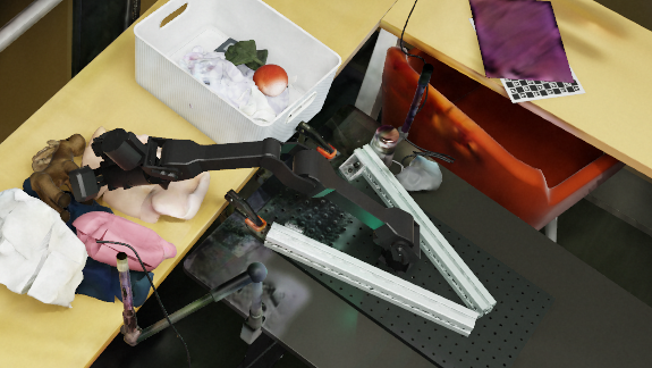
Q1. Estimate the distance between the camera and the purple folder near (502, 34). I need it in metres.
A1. roughly 2.84 m

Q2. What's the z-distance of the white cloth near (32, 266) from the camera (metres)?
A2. roughly 2.09 m

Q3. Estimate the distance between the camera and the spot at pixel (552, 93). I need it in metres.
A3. roughly 2.75 m

